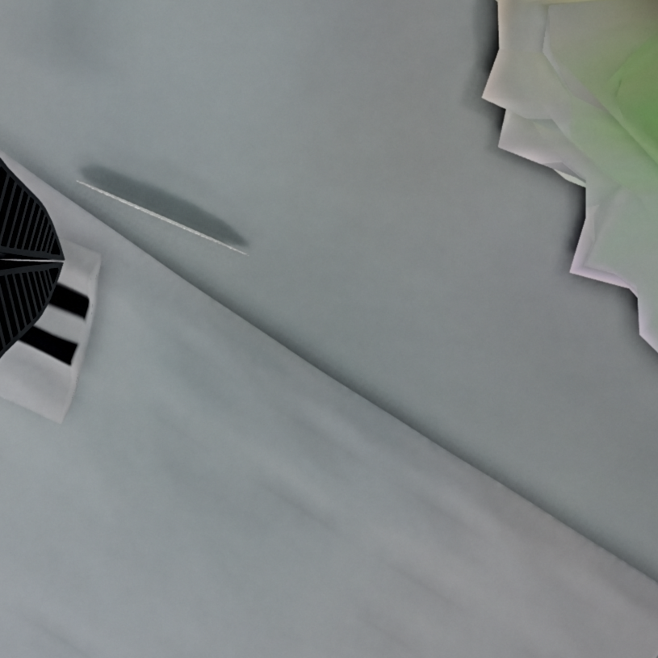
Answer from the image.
hand lateral shift for the spot at pixel column 369, row 14	10.0 cm to the right
distance from camera to the spot at pixel column 369, row 14	20.3 cm
